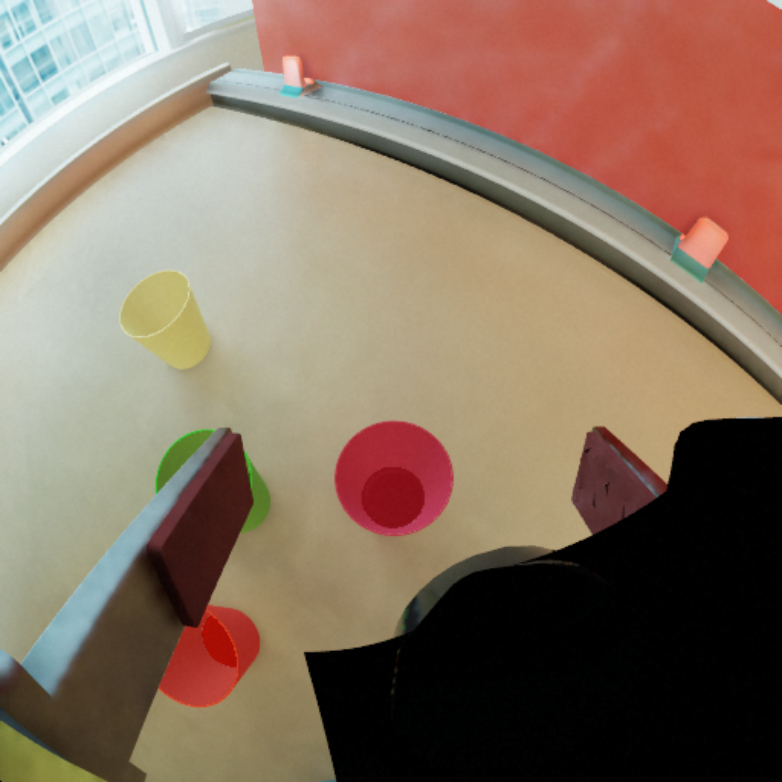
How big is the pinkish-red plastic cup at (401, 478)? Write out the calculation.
Real size ≈ 7.8 cm
Edges: (334, 478), (453, 478)
Size in the image = 453 - 334 = 119 px
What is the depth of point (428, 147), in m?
0.491
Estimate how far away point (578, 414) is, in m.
0.356
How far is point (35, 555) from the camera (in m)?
0.286
